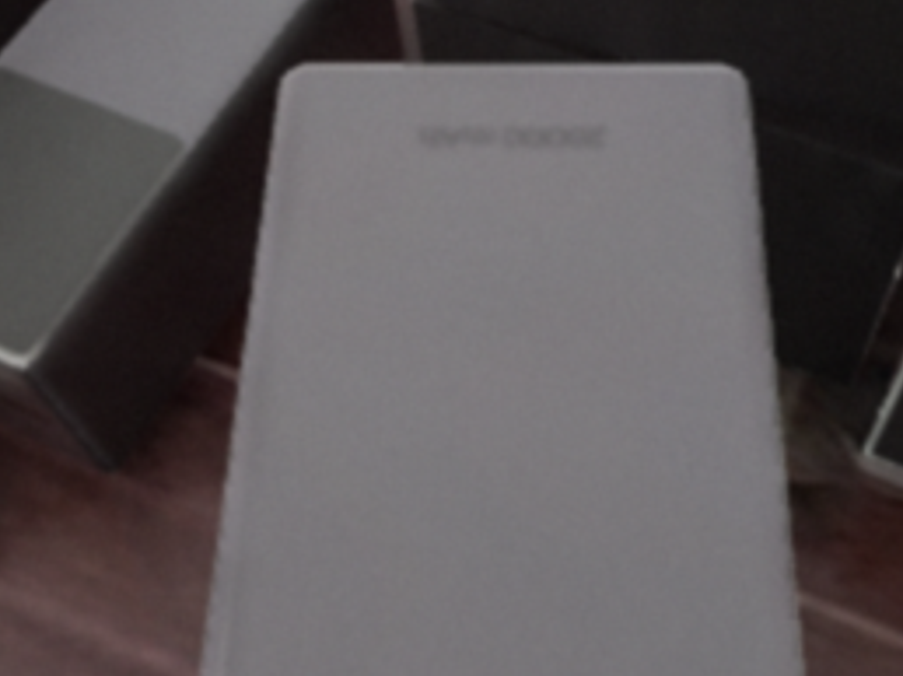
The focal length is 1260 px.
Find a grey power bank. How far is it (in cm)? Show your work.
Location: (439, 660)
Endpoints: (217, 548), (790, 548)
Size in pixels = 790 − 217 = 573 px
True size ≈ 5.0 cm
Depth = focal length × true size / size in pixels = 1260 × 5.0 / 573 = 11.0 cm
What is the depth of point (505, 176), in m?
0.129
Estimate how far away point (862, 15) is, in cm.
19.1
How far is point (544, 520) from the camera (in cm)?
11.1
